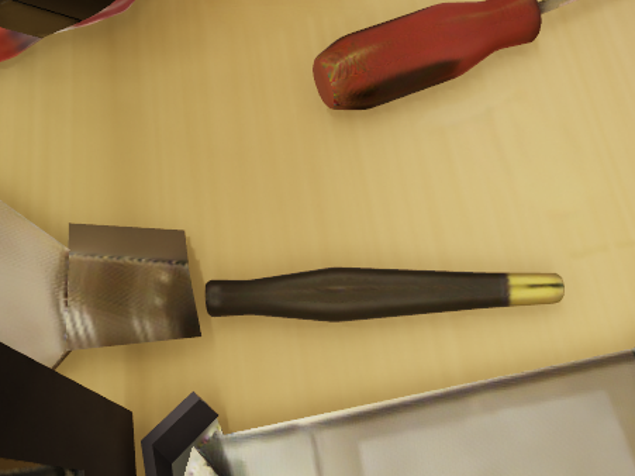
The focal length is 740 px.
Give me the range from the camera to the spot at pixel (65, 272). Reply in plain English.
Around 8.9 inches.

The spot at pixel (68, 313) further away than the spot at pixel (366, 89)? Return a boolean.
false

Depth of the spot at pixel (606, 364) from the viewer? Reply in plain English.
Somewhere near 8.5 inches.

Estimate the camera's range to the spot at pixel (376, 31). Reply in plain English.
I'd say 10.1 inches.

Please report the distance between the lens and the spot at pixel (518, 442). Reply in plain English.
It's about 8.2 inches away.

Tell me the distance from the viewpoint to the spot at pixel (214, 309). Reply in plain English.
I'd say 8.8 inches.

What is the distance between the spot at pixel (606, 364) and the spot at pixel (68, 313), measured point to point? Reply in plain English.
About 6.3 inches.

